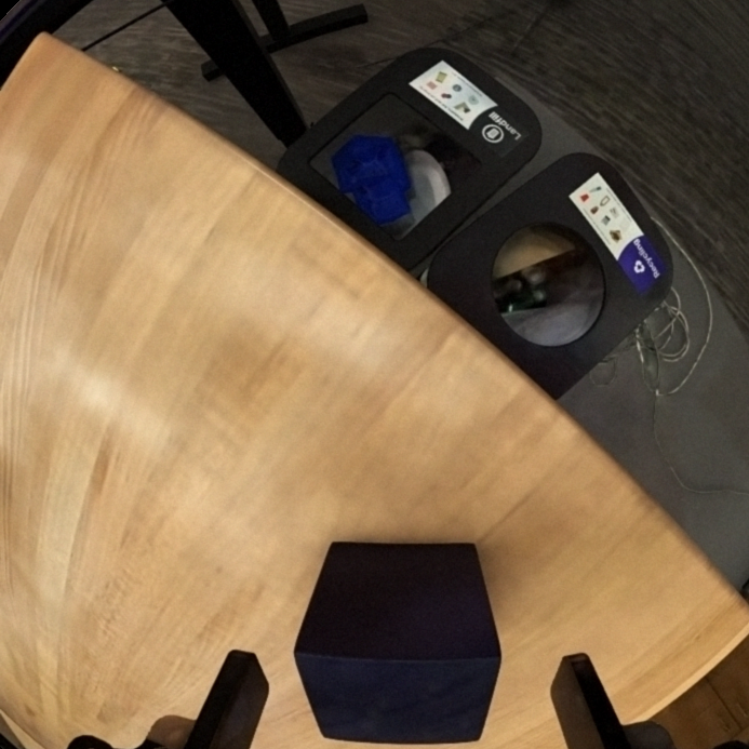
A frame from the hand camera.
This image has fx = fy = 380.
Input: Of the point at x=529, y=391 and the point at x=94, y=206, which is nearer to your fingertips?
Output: The point at x=529, y=391.
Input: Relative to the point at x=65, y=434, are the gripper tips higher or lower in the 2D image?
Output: Lower.
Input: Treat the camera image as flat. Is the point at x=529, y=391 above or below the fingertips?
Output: Above.
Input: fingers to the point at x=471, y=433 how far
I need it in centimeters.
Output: Roughly 7.0 centimeters.
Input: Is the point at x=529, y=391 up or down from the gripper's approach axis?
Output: Up.
